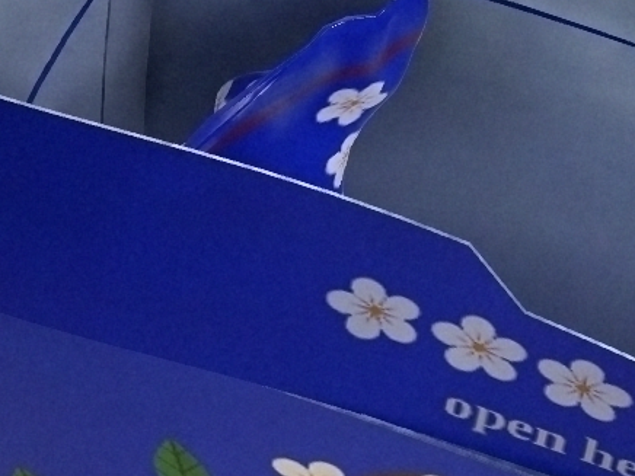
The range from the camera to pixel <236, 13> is 49.7 cm.
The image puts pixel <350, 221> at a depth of 41.9 cm.
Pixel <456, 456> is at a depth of 45.0 cm.
